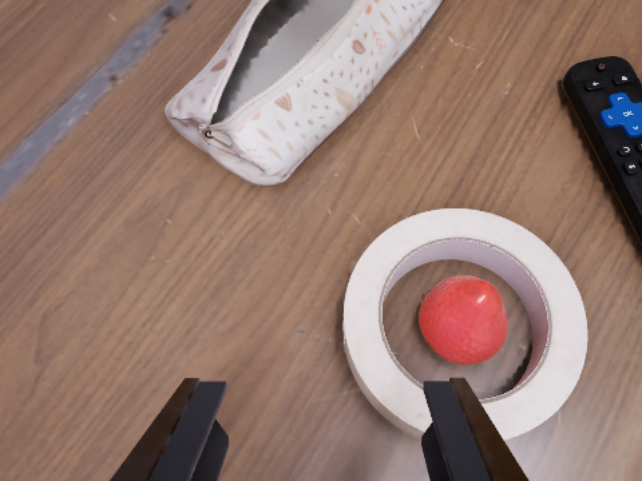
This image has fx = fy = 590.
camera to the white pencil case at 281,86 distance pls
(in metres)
0.314 m

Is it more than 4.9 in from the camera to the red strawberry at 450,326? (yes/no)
yes

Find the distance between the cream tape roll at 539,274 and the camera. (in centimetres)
28.3 cm

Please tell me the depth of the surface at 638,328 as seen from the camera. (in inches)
11.7 in

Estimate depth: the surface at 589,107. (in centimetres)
33.1 cm

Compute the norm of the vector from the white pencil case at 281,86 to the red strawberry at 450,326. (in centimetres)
15.2 cm

